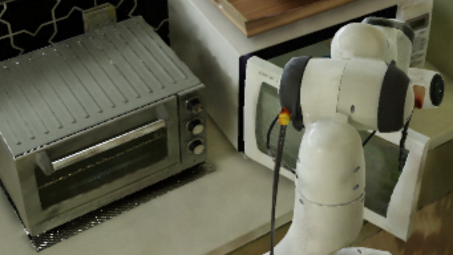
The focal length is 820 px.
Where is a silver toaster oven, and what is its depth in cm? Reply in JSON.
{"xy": [65, 171], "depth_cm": 165.8}
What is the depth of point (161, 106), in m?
1.703
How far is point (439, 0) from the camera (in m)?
2.145
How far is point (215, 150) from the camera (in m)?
1.957
